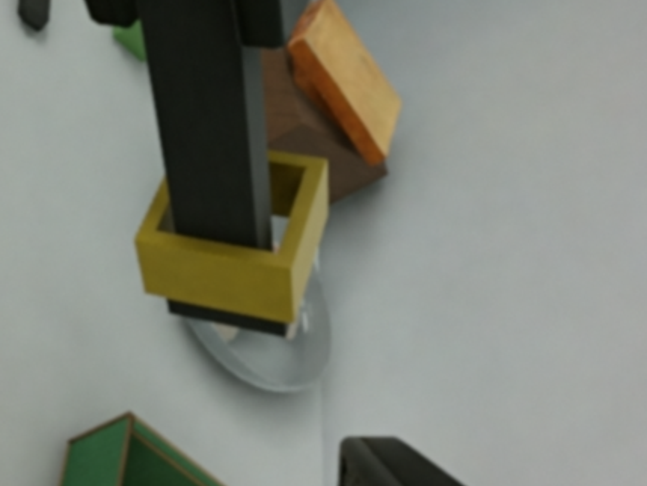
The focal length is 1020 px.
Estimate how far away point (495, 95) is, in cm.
83.6
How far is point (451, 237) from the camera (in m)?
0.763
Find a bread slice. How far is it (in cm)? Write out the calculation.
Pixel: (335, 67)
Opposite edges: (306, 17), (390, 142)
Span in the image = √((390 - 306)² + (142 - 17)²) = 151 px
Physical span ≈ 11.8 cm
Distance = focal length × physical span / span in the image = 1020 × 11.8 / 151 = 79.7 cm
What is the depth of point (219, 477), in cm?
60.7
